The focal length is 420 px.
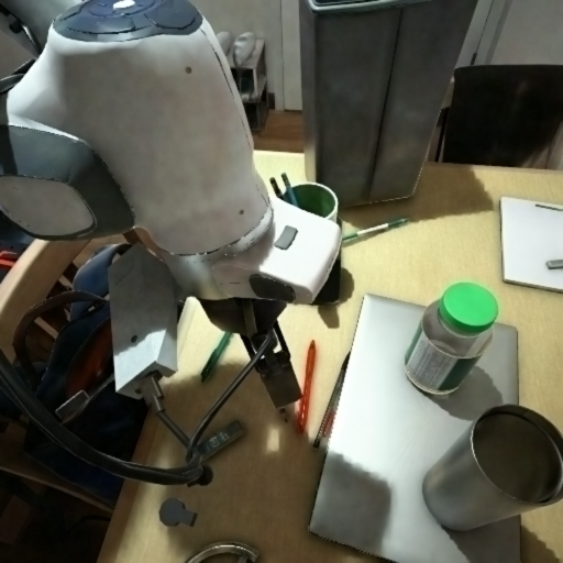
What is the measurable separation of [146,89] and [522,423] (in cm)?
39.9

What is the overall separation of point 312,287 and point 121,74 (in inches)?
6.18

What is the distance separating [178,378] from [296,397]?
298mm

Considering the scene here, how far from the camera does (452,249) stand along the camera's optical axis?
75.0 centimetres

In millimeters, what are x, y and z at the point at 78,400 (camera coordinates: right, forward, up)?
(-66, 138, -39)

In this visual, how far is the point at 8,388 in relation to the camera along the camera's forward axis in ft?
0.48

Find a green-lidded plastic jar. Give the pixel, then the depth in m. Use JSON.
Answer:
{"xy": [429, 361], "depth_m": 0.513}

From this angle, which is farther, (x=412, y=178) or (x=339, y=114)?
(x=412, y=178)

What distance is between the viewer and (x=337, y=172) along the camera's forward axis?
2.424 feet

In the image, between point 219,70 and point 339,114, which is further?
point 339,114

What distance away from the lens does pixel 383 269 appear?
72.8 cm

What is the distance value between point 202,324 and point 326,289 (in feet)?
0.68

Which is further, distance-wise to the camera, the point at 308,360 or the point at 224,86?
the point at 308,360

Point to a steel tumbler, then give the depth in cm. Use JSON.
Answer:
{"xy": [512, 451], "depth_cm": 41.5}

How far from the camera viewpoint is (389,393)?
57.4cm

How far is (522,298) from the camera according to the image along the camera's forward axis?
684 mm

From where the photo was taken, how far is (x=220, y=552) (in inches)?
19.10

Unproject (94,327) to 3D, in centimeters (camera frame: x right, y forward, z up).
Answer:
(-26.4, 59.7, -6.4)

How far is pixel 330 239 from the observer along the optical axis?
29.2 centimetres
